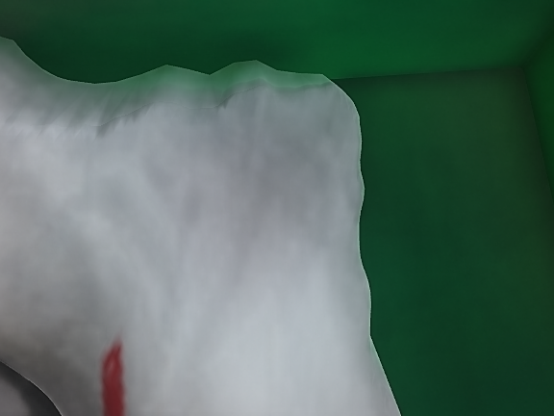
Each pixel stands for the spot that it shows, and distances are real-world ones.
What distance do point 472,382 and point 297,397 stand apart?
13.4cm

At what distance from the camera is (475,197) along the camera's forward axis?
0.292 m

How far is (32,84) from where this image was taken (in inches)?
8.34

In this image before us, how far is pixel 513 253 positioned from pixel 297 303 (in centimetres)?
14.5

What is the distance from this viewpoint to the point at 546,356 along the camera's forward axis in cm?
27.4

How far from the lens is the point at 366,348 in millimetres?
182

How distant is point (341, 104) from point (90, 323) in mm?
111

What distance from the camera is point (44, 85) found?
215 millimetres

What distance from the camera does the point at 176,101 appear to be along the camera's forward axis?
8.02 inches

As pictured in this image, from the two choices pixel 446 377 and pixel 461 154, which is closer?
pixel 446 377

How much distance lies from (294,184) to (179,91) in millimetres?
50

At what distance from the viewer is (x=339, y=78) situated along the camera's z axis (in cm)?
30.6

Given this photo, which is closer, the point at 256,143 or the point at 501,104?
the point at 256,143

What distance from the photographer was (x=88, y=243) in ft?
0.535

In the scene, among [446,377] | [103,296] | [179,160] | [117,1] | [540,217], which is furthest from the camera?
[540,217]

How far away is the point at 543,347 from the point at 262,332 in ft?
0.516

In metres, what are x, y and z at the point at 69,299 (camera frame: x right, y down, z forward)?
(-0.045, 0.020, 0.155)

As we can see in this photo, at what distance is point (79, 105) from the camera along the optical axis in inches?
8.08

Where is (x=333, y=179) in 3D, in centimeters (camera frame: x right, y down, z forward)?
(1.6, -0.8, 20.3)

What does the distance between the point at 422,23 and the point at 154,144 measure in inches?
5.19

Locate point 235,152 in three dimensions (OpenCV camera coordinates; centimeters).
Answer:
(-1.1, -1.5, 19.3)

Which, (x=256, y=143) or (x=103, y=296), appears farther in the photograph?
(x=256, y=143)

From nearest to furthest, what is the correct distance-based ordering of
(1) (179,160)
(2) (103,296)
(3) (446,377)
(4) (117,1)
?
(2) (103,296), (1) (179,160), (4) (117,1), (3) (446,377)
